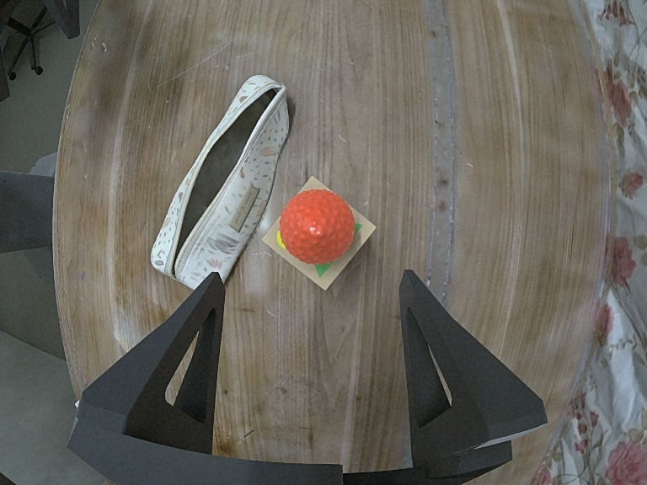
In this picture, how far from the camera is the pen bag at <250, 162>? Answer in mm. Number only. Answer: 245
i need the depth for the orange-red dimpled toy at <312, 233>
Answer in mm. Number only. Answer: 129
I want to know how far the orange-red dimpled toy at <312, 233> is from pixel <436, 408>. Answer in mm. Number only. Answer: 88
Give an estimate of the distance between pixel <426, 112> and the pen bag at <250, 162>. Answer in mm. Number only. Answer: 179
Which is farther out, pixel <494, 204> or pixel <436, 408>? Answer: pixel <494, 204>
